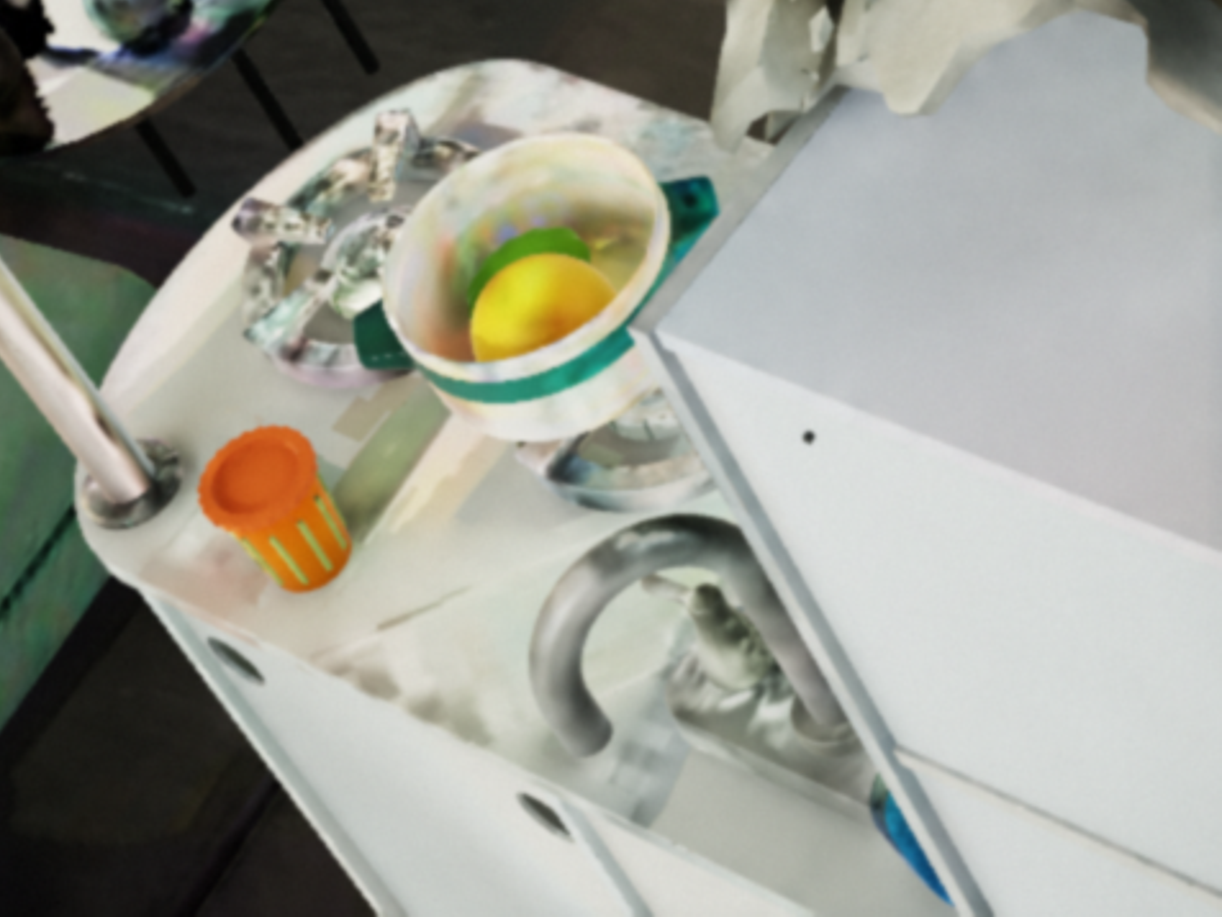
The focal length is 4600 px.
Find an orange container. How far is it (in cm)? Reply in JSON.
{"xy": [306, 563], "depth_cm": 188.4}
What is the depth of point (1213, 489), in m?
1.247
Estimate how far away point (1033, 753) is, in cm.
144.9
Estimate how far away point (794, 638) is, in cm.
167.3
